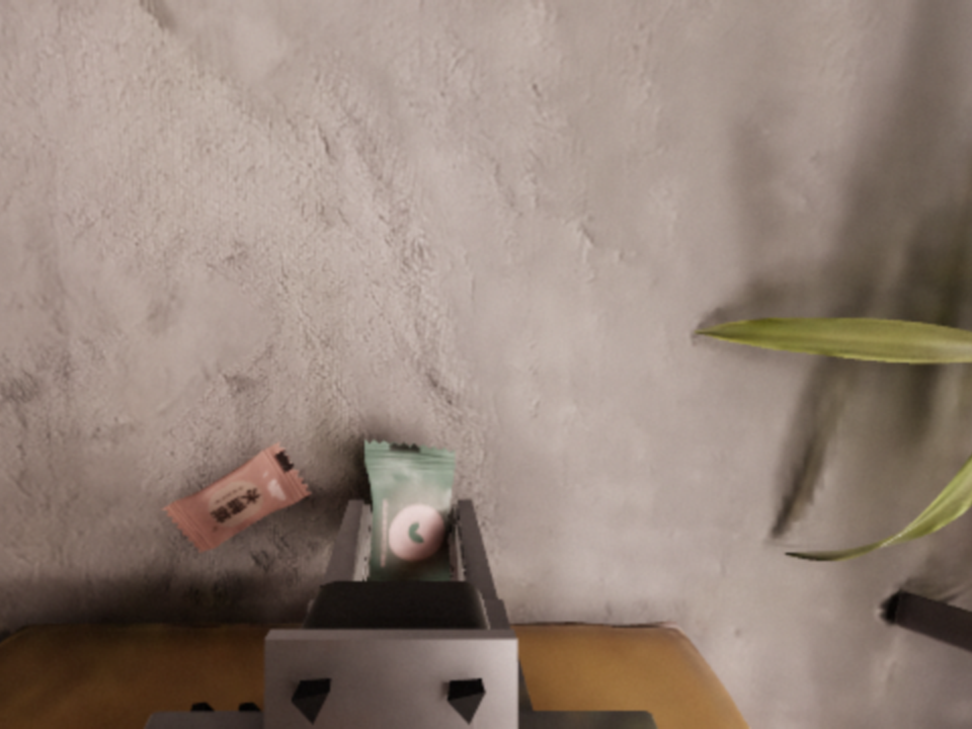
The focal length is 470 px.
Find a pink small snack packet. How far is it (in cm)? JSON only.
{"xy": [274, 482], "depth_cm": 16.8}
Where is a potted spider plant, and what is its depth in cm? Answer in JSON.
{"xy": [875, 333], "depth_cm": 13.0}
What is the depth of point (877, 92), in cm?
14.6
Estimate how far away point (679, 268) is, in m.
0.156
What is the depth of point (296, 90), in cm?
14.7
